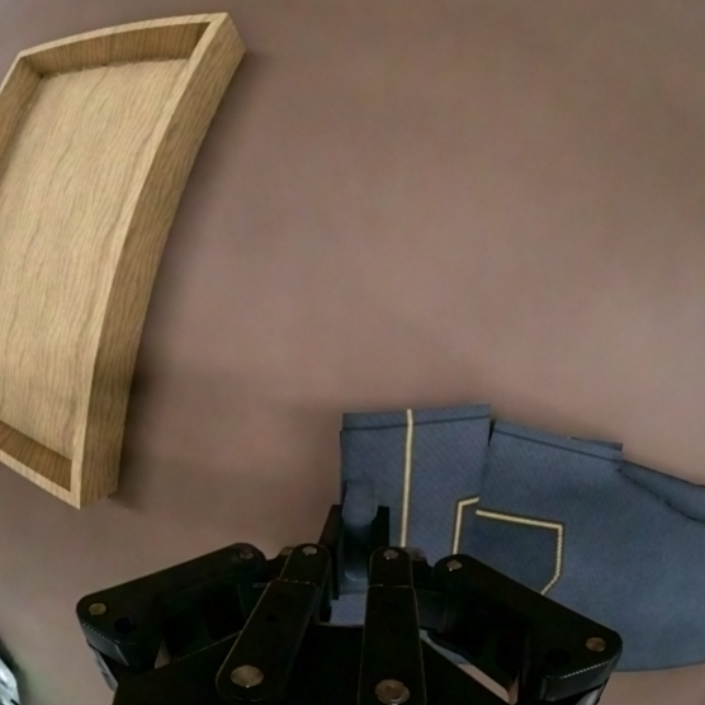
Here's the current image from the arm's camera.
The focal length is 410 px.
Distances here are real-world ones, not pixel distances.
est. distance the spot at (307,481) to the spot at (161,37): 11.9 inches
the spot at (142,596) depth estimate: 3.1 inches
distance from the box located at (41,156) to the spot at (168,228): 6.2 inches
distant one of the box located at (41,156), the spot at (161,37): The box located at (41,156)
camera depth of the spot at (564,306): 7.9 inches
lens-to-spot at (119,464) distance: 8.7 inches
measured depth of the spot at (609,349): 7.8 inches
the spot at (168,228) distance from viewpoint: 8.6 inches
